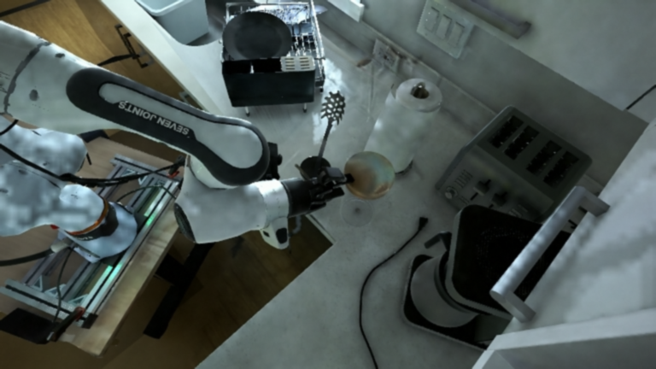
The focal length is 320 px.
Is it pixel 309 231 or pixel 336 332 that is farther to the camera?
pixel 309 231

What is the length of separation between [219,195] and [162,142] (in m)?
0.13

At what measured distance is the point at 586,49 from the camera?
477 millimetres

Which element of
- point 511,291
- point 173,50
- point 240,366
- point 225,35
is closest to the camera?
point 511,291

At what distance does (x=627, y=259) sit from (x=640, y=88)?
0.37 m

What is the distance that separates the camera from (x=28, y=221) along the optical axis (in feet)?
2.14

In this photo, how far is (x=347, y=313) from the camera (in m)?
0.78

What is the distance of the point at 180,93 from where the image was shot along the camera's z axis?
1209mm

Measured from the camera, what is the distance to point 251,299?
1651 mm

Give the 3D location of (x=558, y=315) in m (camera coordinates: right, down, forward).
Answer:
(0.185, 0.105, 0.256)

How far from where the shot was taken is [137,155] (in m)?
1.17

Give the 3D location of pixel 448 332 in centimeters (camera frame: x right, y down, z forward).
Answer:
(28.1, 34.4, 74.0)

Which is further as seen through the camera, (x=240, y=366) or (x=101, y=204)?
(x=101, y=204)

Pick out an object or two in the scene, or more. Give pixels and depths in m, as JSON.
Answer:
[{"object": "cutlery caddy", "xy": [268, 79], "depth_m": 0.938}, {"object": "white paper towel roll", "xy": [401, 117], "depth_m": 0.784}, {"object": "slotted utensil", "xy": [316, 166], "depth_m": 0.835}]

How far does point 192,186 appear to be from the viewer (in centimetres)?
51.1

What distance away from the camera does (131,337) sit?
153.4 cm

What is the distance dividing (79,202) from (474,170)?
98.1 cm

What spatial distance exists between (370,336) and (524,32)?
0.69 meters
